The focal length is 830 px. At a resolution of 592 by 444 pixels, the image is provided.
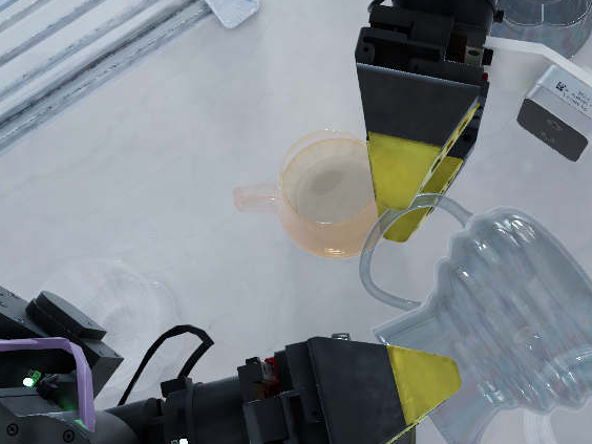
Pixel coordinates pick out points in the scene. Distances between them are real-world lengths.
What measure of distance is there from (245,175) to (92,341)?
299 millimetres

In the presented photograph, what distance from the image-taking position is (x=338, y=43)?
73.3 cm

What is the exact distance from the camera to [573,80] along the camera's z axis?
416 millimetres

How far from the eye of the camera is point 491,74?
18.10 inches

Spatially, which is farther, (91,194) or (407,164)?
(91,194)

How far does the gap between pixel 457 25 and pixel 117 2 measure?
44.9 centimetres

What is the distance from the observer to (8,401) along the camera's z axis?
0.358 m

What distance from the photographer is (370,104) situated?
0.392m

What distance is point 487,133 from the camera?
0.698 m

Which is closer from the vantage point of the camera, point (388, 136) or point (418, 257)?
point (388, 136)

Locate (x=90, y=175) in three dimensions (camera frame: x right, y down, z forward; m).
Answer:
(-0.182, -0.041, 0.744)

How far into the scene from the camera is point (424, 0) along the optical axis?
43.8 cm

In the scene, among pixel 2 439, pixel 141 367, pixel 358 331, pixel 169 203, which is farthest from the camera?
pixel 169 203

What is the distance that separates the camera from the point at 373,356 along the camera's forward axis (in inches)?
14.33

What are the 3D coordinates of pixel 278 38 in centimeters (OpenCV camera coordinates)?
(-1.5, -16.4, 74.2)

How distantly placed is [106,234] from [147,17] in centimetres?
20.4

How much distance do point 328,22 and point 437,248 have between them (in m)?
0.224
